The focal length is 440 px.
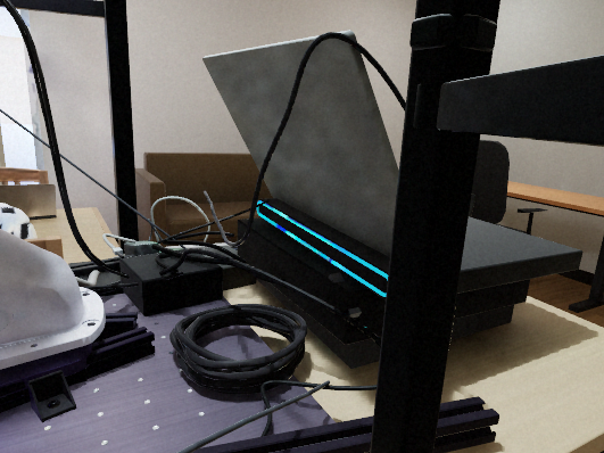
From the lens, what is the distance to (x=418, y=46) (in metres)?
0.217

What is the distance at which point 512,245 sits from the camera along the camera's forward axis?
23.07 inches

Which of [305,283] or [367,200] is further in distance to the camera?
[305,283]

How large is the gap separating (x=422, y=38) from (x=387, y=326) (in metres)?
0.158

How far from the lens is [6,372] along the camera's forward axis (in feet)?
1.373

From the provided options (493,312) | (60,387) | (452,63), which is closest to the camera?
(452,63)

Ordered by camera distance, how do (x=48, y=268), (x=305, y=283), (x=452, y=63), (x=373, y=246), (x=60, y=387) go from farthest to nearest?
1. (x=305, y=283)
2. (x=373, y=246)
3. (x=48, y=268)
4. (x=60, y=387)
5. (x=452, y=63)

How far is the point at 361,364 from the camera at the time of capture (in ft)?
1.664

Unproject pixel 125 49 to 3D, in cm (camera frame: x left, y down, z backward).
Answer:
(27.6, -27.7, -71.5)

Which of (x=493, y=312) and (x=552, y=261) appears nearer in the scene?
(x=552, y=261)

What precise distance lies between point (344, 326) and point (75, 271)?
43.3 cm

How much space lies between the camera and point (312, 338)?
1.887ft

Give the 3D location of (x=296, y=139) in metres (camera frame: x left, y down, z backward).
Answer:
(0.006, -0.103, -0.527)

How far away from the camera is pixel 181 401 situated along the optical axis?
0.428 metres

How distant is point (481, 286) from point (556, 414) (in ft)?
0.489

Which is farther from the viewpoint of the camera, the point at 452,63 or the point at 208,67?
the point at 208,67

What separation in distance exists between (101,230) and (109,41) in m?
0.959

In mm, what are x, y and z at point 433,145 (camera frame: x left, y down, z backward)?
(-66, -40, -218)

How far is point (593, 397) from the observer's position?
1.539ft

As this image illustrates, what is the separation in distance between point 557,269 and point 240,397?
0.432m

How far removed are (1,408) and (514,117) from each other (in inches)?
18.50

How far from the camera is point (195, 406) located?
0.420 metres

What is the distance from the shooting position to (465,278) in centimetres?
47.6
